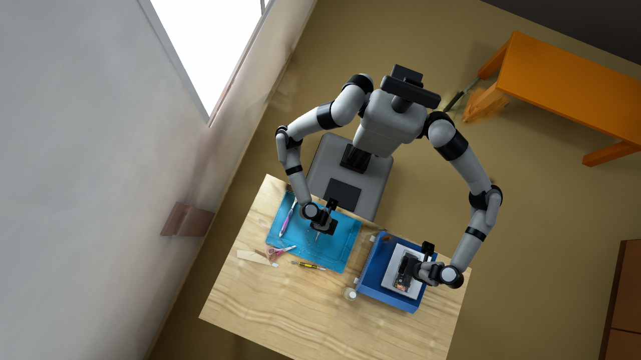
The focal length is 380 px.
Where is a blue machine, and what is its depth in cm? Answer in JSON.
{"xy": [381, 251], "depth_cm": 156.3}
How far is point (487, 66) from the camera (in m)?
2.640
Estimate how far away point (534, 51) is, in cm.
232.5
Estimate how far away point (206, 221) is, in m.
2.220
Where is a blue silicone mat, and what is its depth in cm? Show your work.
Pixel: (326, 256)
Edges: (275, 216), (352, 247)
Size in pixels = sqrt((352 - 275)^2 + (247 - 216)^2) = 83 px
Real size ≈ 36.0 cm
Depth = focal length * real size / size in pixels = 380 * 36.0 / 83 = 164.8 cm
